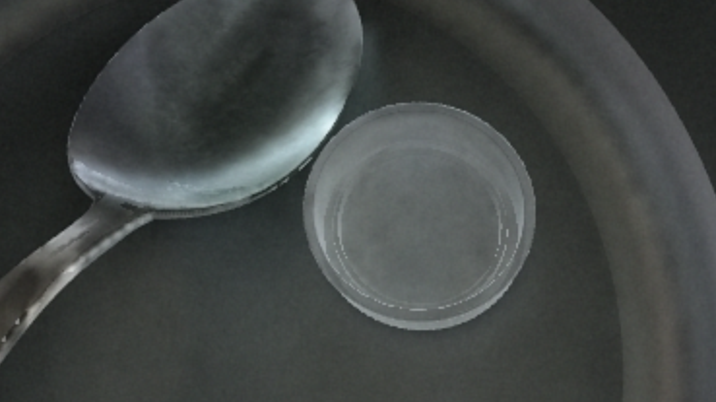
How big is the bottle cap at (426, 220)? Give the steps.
Actual size ~ 2.9 cm
Endpoints: (338, 132), (502, 295)
Size in the image = sqrt((502 - 338)**2 + (295 - 132)**2) = 231 px
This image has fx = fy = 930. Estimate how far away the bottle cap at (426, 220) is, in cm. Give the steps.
Depth = focal length * actual size / size in the image = 930 * 2.9 / 231 = 11.7 cm
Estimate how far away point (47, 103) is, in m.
0.151
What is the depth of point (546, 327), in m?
0.119
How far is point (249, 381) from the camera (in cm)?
12.4
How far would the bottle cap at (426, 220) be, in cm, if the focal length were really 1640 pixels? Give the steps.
Depth = focal length * actual size / size in the image = 1640 * 2.9 / 231 = 20.6 cm
